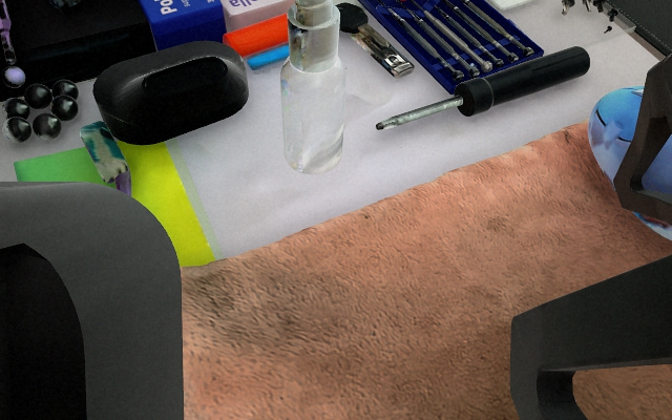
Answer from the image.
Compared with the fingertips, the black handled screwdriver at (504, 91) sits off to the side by 103 millimetres right.
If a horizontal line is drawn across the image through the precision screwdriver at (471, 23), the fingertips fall below it.
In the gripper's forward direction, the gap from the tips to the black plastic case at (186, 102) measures 177 millimetres.
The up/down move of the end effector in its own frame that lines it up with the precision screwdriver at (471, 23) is 120 millimetres up.
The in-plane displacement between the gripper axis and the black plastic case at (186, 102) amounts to 56 millimetres left and 62 millimetres up.
